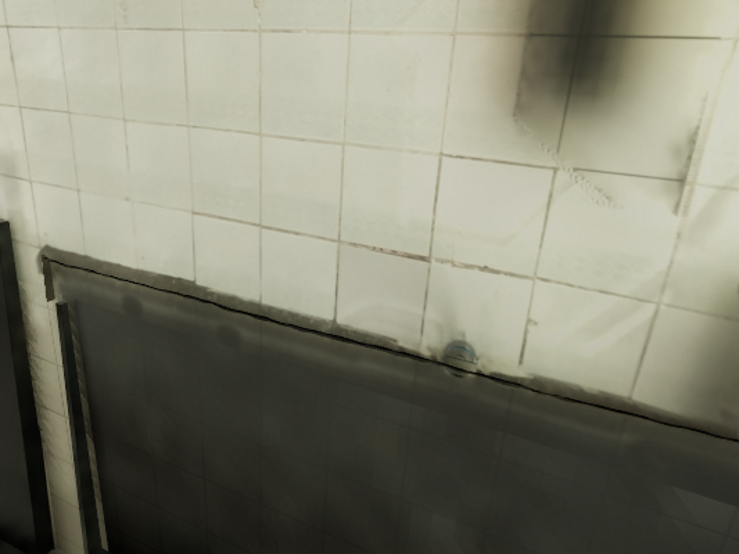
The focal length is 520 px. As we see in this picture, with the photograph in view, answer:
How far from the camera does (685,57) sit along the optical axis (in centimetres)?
58.3

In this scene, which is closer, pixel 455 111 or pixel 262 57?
pixel 455 111

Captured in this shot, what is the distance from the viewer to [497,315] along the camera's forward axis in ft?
2.494

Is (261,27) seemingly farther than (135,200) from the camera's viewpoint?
No

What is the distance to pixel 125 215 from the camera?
1020mm

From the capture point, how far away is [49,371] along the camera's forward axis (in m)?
1.294

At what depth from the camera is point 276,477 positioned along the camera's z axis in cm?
105.5

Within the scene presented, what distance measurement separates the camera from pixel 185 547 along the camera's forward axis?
126.2cm

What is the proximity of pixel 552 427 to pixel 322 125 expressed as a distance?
57.0cm

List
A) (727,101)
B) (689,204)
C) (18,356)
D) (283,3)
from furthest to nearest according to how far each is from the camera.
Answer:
1. (18,356)
2. (283,3)
3. (689,204)
4. (727,101)

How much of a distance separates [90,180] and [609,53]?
946 mm

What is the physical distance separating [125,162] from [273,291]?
38.9 cm

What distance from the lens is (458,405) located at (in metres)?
0.831

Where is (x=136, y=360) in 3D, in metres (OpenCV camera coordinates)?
(-0.515, 0.186, 1.134)

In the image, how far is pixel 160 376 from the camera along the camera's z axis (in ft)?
3.659

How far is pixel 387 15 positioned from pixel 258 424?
0.770 metres

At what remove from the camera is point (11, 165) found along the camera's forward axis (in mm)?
1128

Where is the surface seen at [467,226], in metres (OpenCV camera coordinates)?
(0.140, -0.072, 0.740)

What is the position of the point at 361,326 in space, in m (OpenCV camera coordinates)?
(-0.014, 0.082, 0.865)

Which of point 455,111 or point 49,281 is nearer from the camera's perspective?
point 455,111

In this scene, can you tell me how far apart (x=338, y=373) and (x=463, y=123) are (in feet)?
1.537

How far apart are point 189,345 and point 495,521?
2.174ft

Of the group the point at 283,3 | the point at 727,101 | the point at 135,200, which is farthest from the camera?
the point at 135,200
